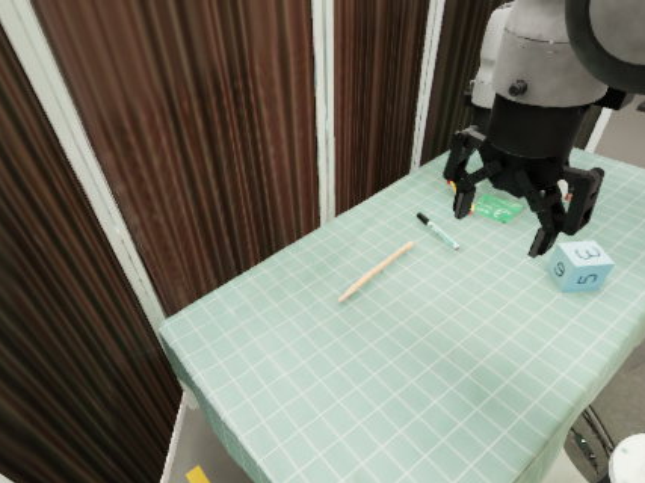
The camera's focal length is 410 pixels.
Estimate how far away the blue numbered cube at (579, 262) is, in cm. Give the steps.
True span ≈ 9.3 cm
Edges: (578, 241), (581, 291)
Span in the image = √((581 - 578)² + (291 - 241)²) = 50 px
Distance from the camera = focal length × true span / span in the image = 410 × 9.3 / 50 = 76.3 cm
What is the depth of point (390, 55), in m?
1.172
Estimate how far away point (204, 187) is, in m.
1.001
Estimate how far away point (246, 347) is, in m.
0.754
